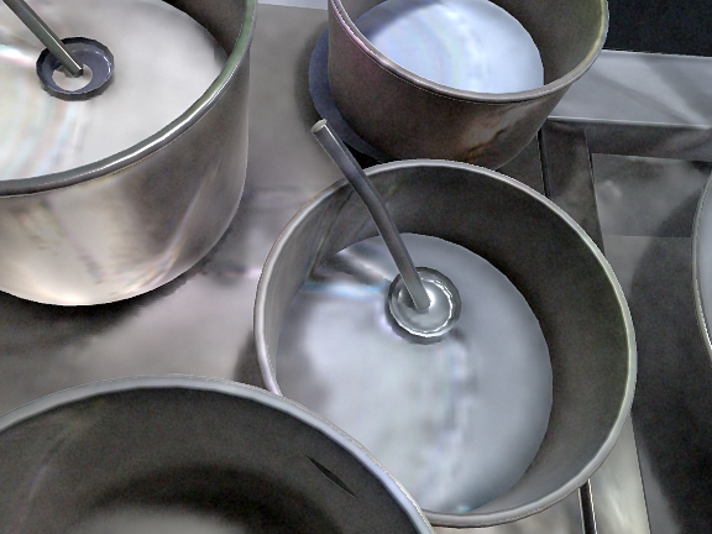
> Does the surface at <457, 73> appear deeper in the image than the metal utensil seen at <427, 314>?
Yes.
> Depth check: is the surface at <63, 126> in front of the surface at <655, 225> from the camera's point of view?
Yes.
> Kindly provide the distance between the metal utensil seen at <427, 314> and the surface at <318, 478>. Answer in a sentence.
The actual distance between the metal utensil seen at <427, 314> and the surface at <318, 478> is close to 9.1 centimetres.
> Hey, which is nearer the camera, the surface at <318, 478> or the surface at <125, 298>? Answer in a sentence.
Of the surface at <125, 298> and the surface at <318, 478>, the one nearer the lens is the surface at <318, 478>.
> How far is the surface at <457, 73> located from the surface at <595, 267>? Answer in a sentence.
The segment joining the surface at <457, 73> and the surface at <595, 267> has a length of 14.9 centimetres.
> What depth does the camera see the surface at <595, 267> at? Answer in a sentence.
Seen from the camera, the surface at <595, 267> lies at a depth of 25.1 centimetres.
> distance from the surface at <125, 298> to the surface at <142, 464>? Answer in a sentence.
Taking depth into account, the surface at <125, 298> and the surface at <142, 464> are 8.0 centimetres apart.
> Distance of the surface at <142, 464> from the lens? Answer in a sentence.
The z-distance from the camera to the surface at <142, 464> is 24.4 centimetres.
